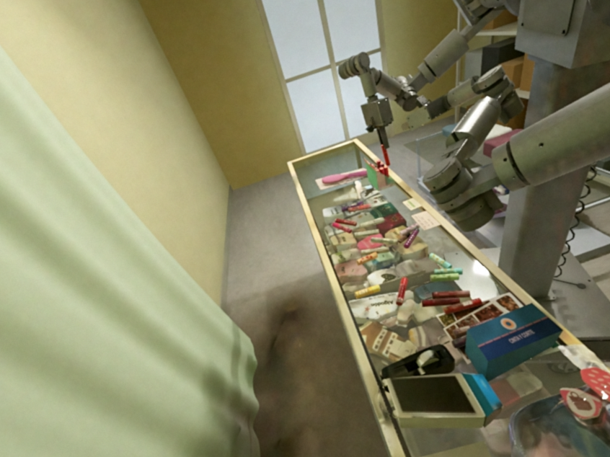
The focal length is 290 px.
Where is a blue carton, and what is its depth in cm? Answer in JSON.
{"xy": [529, 337], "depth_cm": 53.2}
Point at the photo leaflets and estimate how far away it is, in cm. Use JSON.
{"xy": [510, 305], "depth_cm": 66.2}
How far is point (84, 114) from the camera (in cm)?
133.4
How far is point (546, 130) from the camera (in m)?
0.455
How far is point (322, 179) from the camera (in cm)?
134.9
